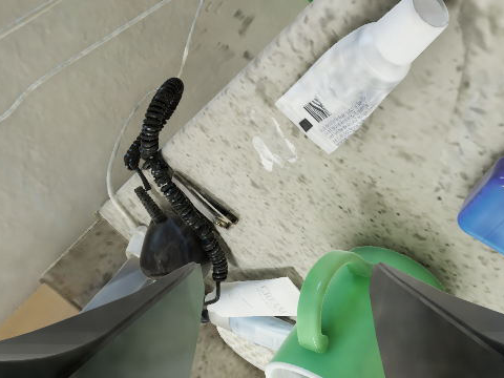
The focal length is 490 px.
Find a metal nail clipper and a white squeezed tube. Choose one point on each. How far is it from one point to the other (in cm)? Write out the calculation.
Metal nail clipper: pixel (196, 198), depth ~ 34.3 cm
White squeezed tube: pixel (322, 97), depth ~ 20.8 cm
Offset in the image plane ~ 8.9 cm
Depth offset = 34.3 - 20.8 = 13.5 cm
Straight-line distance = sqrt(offset in the image plane**2 + depth offset**2) = sqrt(8.9**2 + 13.5**2) = 16.2 cm
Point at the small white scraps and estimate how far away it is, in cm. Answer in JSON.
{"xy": [266, 145], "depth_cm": 27.1}
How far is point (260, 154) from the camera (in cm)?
27.9
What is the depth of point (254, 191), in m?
0.314
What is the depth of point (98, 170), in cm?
53.4
